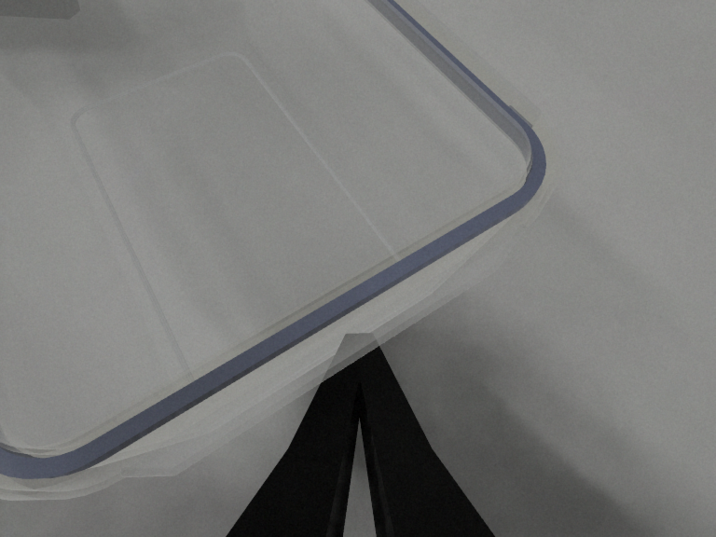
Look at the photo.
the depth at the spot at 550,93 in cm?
21.1 centimetres
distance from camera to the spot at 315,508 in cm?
6.9 centimetres
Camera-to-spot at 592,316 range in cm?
16.0 centimetres
